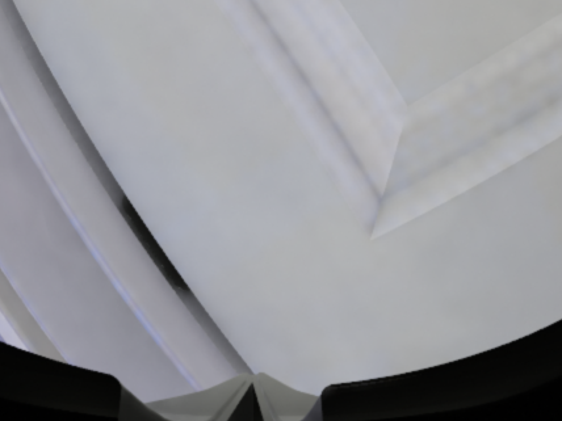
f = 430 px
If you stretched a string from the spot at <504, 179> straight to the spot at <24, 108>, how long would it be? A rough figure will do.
It comes to 30 centimetres.
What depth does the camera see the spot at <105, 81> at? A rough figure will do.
The spot at <105, 81> sits about 26 centimetres away.
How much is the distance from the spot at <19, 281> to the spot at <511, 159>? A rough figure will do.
My estimate is 29 centimetres.
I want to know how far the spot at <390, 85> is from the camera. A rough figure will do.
Roughly 21 centimetres from the viewpoint.
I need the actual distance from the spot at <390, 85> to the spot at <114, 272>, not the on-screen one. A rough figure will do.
Roughly 21 centimetres in a straight line.
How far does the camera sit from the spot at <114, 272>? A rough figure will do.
About 27 centimetres from the camera.
